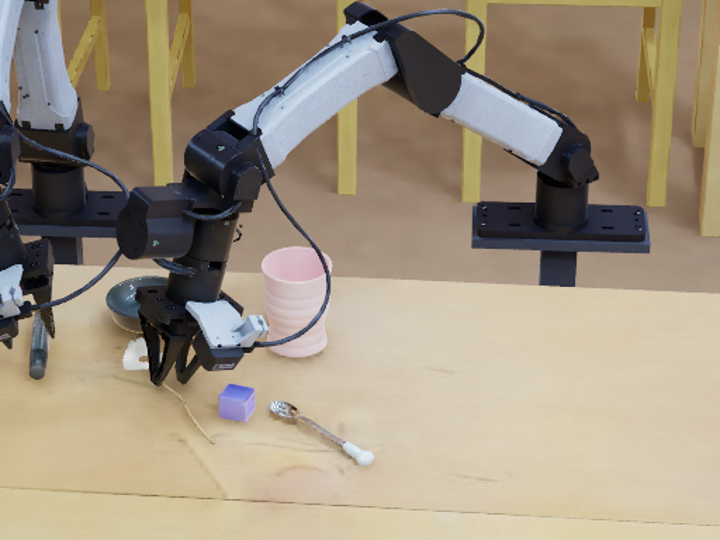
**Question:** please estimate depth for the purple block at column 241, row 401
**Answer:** 261 cm

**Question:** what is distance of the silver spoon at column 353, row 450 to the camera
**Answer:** 256 cm

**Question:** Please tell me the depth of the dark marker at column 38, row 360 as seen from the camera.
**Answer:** 269 cm

